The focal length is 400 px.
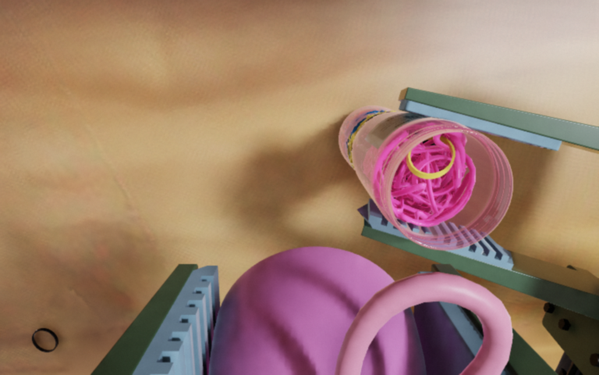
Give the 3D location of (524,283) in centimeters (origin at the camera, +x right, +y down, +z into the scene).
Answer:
(6.9, 2.9, 12.3)

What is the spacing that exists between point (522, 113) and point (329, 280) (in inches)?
3.43

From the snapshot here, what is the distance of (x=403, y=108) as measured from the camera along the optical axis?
122 mm

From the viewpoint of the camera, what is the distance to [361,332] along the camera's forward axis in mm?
37

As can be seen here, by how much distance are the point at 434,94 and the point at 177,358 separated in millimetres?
99

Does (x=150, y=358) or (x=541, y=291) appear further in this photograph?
(x=541, y=291)

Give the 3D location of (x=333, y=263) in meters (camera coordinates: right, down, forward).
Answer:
(0.006, 0.012, 0.065)

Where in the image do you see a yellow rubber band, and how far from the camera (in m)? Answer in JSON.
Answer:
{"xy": [445, 140], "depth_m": 0.125}

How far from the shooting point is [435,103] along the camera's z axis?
0.12m

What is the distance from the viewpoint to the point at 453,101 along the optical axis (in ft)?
0.38

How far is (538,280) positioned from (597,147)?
0.04 meters

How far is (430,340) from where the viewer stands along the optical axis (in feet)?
0.21

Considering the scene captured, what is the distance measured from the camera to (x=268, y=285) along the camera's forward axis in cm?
6.2

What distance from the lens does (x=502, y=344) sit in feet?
0.12

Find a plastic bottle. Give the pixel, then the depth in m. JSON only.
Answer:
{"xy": [496, 183], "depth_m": 0.111}

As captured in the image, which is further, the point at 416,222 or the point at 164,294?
the point at 416,222

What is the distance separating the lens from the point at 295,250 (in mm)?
69

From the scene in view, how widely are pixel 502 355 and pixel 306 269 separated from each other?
0.03 m
